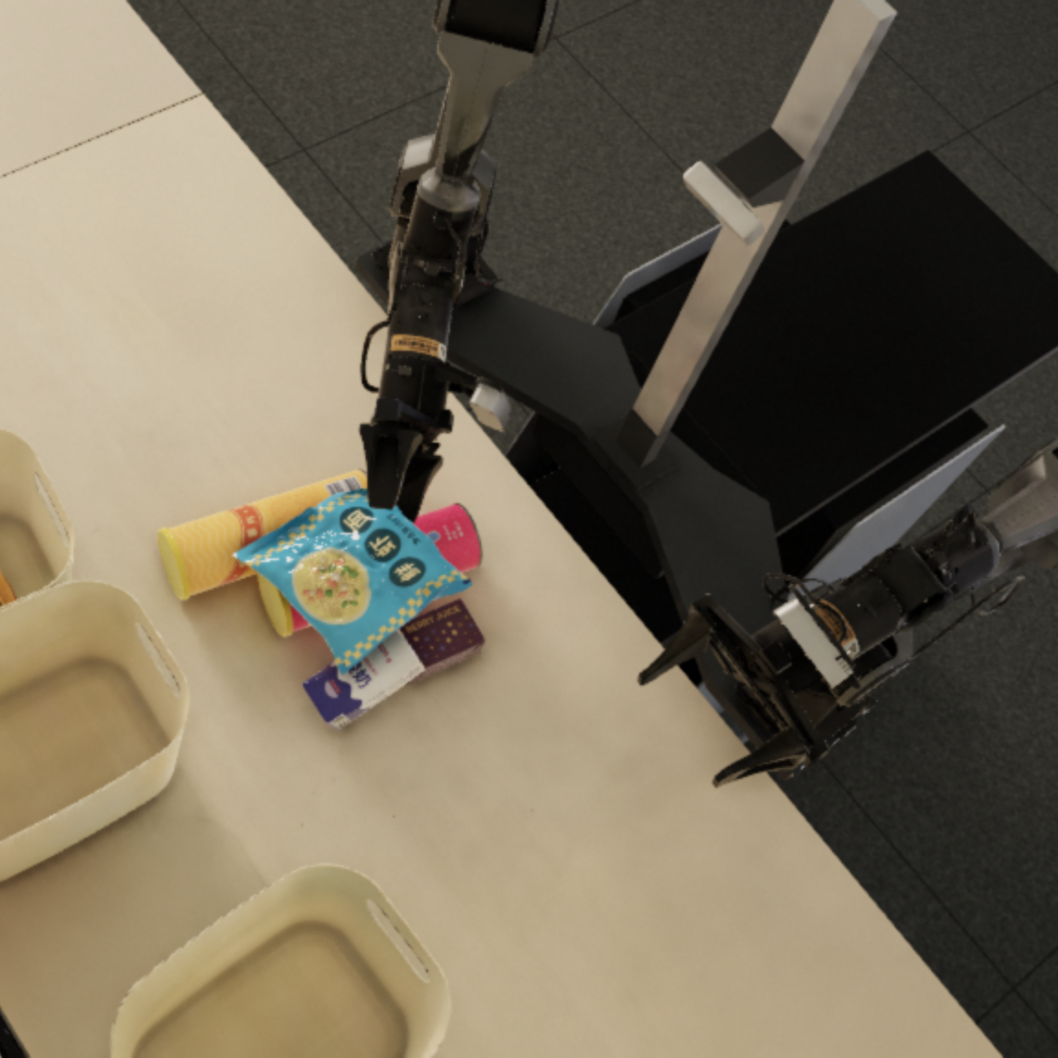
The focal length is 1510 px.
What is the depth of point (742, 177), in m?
1.160
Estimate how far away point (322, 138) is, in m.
2.740
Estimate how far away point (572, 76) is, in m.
2.914
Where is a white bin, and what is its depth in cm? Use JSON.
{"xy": [37, 719], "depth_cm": 135.9}
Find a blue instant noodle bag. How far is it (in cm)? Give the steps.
Pixel: (357, 548)
Opposite edges: (302, 512), (403, 624)
Size in pixels = sqrt((403 - 302)^2 + (624 - 512)^2) = 151 px
Real size: about 14.5 cm
Distance = focal length * real size / size in pixels = 1510 * 14.5 / 151 = 145.0 cm
